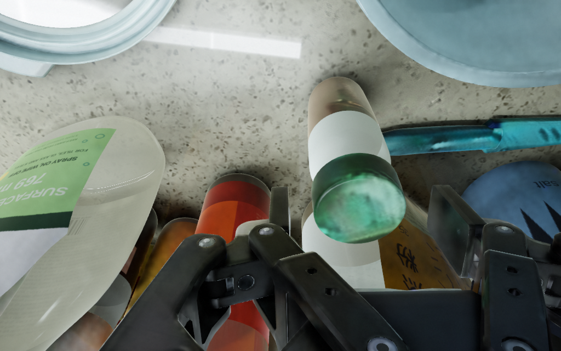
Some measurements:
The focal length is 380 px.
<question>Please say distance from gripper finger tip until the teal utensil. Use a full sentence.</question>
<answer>The teal utensil is located 12.2 cm from the end effector's fingertips.</answer>
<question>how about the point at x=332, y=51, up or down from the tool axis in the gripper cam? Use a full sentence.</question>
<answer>For the jaws to point directly at the point at x=332, y=51, the camera frame direction is up.</answer>
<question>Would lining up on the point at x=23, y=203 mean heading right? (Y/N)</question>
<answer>N</answer>
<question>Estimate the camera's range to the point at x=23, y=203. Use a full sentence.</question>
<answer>Relative to the camera, the point at x=23, y=203 sits at a depth of 19.2 cm.</answer>
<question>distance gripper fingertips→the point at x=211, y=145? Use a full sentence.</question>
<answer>Measured from the fingertips, the point at x=211, y=145 is 14.4 cm away.</answer>
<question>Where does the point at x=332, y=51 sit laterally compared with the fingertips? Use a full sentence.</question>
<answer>Measured left/right from the fingertips, the point at x=332, y=51 sits 0.3 cm to the left.</answer>
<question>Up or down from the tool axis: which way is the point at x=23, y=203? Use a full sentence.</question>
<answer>In the tool frame, the vertical direction toward the point at x=23, y=203 is down.</answer>
